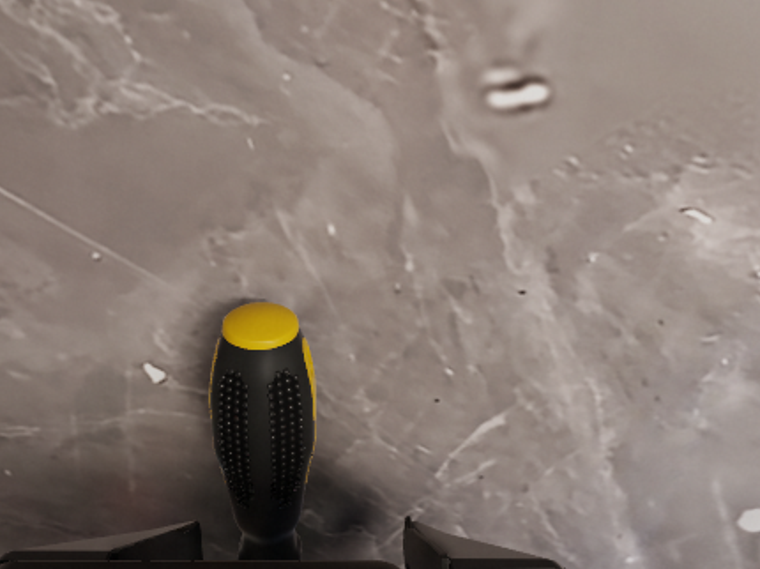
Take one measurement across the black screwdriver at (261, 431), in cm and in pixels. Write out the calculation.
True size ≈ 2.5 cm
Endpoints: (212, 431), (315, 431)
Size in the image = 315 - 212 = 103 px
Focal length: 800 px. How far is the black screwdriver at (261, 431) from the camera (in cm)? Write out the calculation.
Depth = focal length · true size / size in the image = 800 · 2.5 / 103 = 19.4 cm
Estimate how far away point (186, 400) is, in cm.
21.2
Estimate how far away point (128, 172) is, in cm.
18.5
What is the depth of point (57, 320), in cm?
20.1
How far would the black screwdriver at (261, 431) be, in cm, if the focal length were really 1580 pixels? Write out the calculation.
Depth = focal length · true size / size in the image = 1580 · 2.5 / 103 = 38.3 cm
